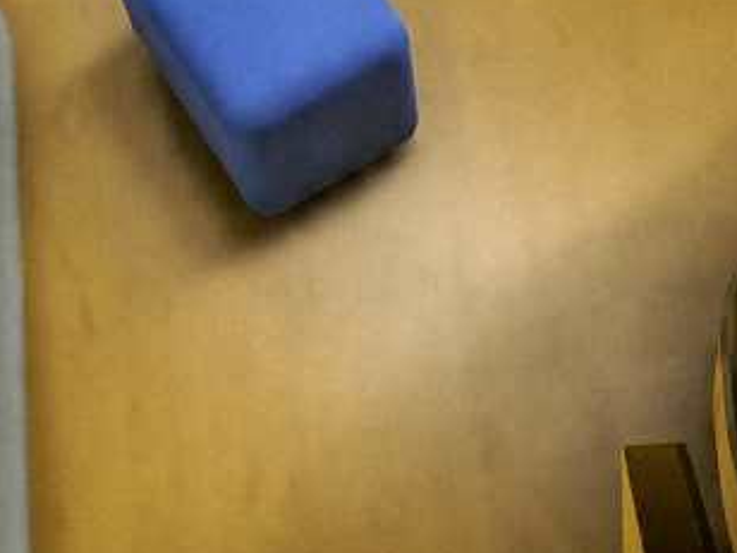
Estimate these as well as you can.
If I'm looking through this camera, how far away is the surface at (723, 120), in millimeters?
231 mm
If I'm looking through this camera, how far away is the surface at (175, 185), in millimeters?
237 mm
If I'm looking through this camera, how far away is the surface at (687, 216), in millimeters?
225 mm
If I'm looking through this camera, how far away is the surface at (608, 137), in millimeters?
232 mm
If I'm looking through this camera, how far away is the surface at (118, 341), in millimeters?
226 mm
